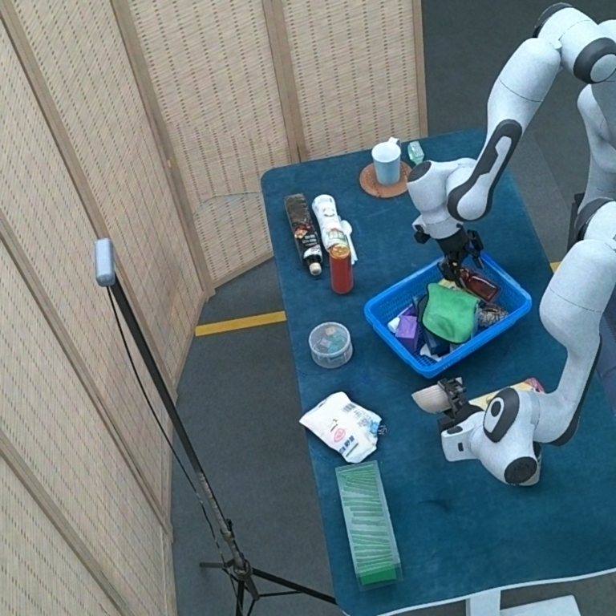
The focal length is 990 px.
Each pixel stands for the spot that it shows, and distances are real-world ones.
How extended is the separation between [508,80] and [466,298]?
1.758ft

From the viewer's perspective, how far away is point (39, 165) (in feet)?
7.45

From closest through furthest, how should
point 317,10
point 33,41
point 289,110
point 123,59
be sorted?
1. point 33,41
2. point 123,59
3. point 317,10
4. point 289,110

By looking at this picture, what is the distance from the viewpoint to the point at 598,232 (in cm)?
183.0

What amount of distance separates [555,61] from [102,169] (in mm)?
1247

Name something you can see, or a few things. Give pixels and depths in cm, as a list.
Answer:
- brown bottle (477,286): 245.5 cm
- green cloth (448,318): 238.4 cm
- cup (380,155): 283.2 cm
- stand (103,251): 157.5 cm
- red can (341,278): 257.0 cm
- blue basket (468,347): 234.3 cm

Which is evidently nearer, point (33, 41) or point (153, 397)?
point (33, 41)

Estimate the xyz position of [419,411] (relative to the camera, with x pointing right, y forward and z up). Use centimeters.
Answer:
(26.7, 237.1, -24.8)

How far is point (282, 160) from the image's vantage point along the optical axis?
339.5 cm

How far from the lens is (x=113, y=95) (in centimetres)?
271.9

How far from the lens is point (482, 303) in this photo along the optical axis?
253.4 centimetres

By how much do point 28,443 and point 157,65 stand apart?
4.555 ft

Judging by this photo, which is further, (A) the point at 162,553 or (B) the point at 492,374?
(A) the point at 162,553

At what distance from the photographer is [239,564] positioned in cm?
246.9

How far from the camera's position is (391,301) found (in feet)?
8.17

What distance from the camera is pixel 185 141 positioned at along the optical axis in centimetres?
311.6

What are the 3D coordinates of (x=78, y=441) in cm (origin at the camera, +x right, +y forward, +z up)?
(-52.0, 223.1, -30.2)

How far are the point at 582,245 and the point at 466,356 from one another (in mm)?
707
